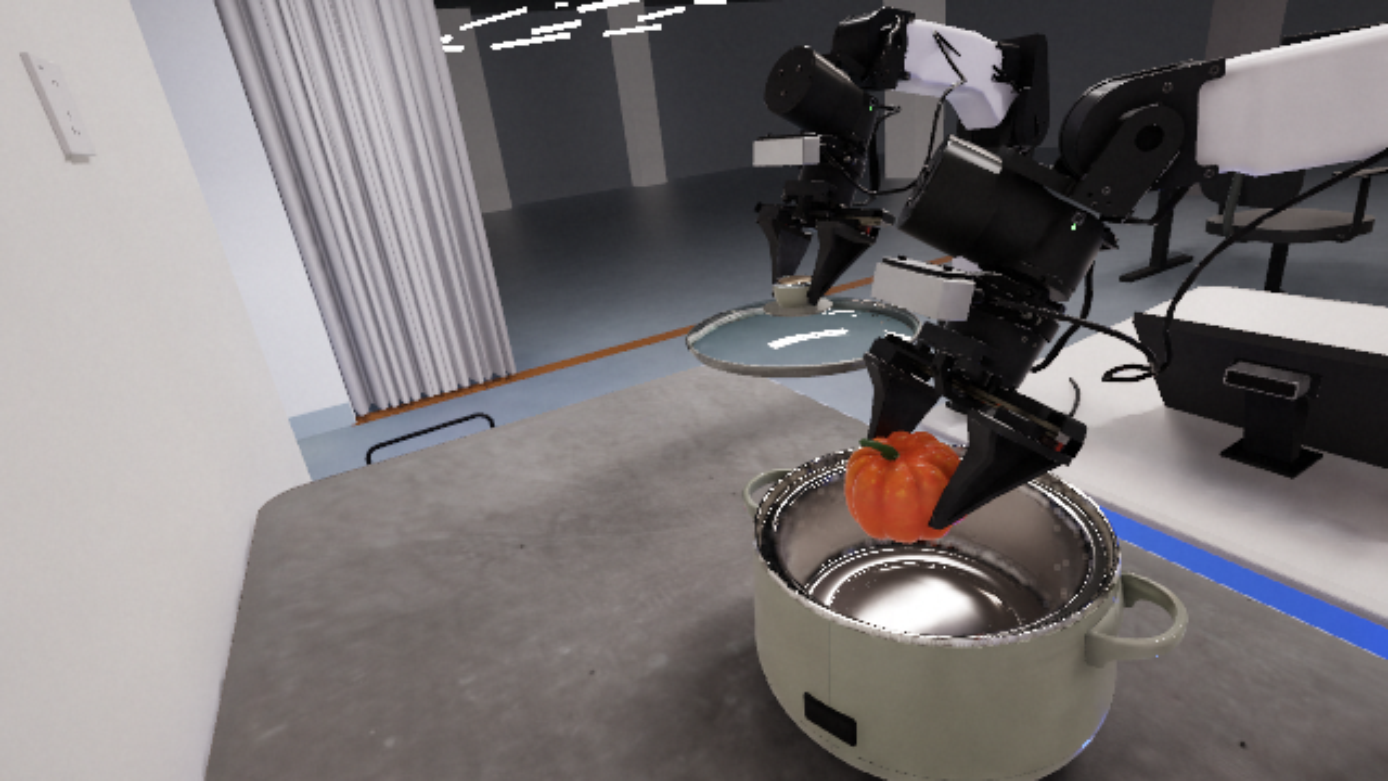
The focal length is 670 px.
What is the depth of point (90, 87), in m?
0.78
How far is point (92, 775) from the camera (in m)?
0.38
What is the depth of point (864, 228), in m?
0.61
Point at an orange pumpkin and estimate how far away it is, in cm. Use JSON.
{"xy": [885, 482], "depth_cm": 41.0}
